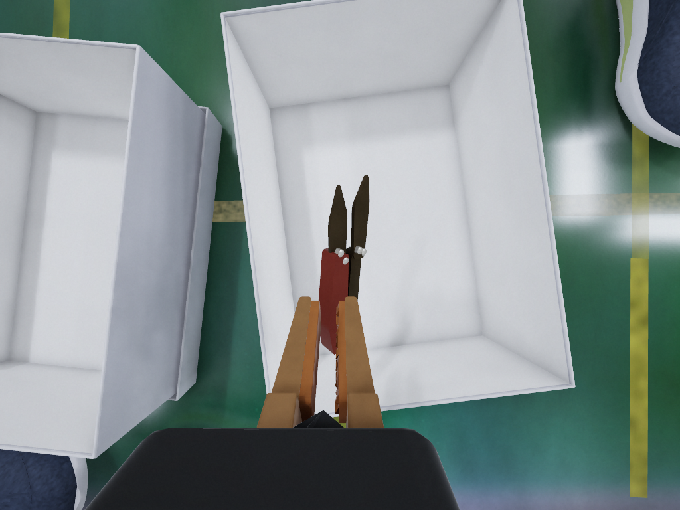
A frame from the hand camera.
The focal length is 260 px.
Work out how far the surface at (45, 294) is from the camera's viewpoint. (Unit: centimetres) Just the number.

30.9

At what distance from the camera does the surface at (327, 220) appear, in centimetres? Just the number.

30.8

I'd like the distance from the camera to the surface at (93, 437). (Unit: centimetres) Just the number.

20.4

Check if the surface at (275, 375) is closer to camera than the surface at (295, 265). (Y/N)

Y

